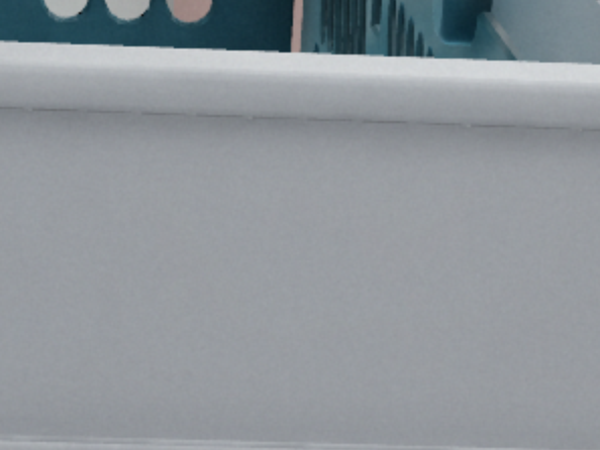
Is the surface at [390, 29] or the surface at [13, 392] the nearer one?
Going with the surface at [13, 392].
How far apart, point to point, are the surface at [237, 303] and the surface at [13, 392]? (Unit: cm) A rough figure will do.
That's roughly 2 cm.
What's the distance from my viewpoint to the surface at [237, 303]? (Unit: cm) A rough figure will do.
The surface at [237, 303] sits about 42 cm away.
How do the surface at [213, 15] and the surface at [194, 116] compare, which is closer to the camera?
That would be the surface at [194, 116].
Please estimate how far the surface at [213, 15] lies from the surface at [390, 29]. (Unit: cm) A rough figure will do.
Close to 9 cm.
